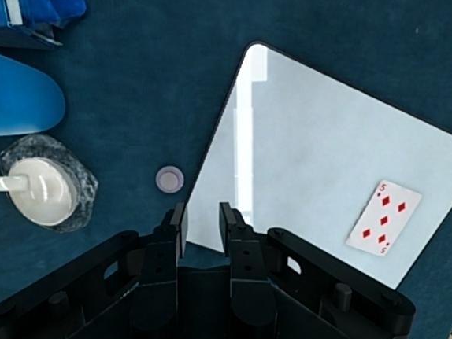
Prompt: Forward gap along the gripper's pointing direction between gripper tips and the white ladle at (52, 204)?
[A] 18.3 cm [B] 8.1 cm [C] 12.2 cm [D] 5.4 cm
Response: B

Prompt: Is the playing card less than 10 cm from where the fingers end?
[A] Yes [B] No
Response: B

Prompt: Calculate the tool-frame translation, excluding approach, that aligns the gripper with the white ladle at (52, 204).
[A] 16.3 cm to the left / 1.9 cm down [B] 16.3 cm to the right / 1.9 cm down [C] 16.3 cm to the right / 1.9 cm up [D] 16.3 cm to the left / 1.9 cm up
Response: A

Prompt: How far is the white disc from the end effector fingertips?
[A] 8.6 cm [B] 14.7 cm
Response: A

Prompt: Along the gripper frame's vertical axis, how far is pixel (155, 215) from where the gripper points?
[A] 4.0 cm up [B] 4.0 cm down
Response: B

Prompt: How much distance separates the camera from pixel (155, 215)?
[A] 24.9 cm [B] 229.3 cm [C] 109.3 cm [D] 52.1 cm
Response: A

